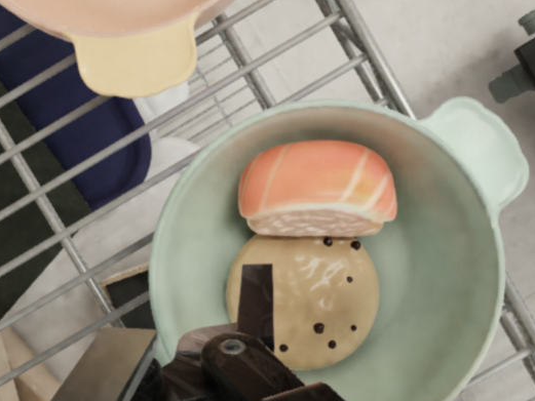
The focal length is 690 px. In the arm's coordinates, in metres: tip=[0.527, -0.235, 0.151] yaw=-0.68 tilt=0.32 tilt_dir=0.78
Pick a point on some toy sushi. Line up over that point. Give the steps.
Toy sushi: at (295, 188)
Going straight down, the gripper lands at: (348, 256)
Offset right in the image ≈ -0.022 m
Offset up in the image ≈ 0.026 m
Image right, in the arm's axes = (cos(yaw), sin(yaw)) = (cos(-0.68), sin(-0.68)) = (0.778, -0.629)
Image up, in the arm's axes = (-sin(yaw), cos(yaw)) = (0.629, 0.778)
Move = offset right × image right + offset up × image up = -0.022 × (0.778, -0.629) + 0.026 × (0.629, 0.778) = (-0.001, 0.034) m
Target = tip + move = (0.527, -0.235) + (-0.001, 0.034) = (0.526, -0.201) m
Distance to move = √((-0.001)² + 0.034²) = 0.034 m
Lined up to begin with (within 0.02 m)? 0.034 ≥ 0.02, so no
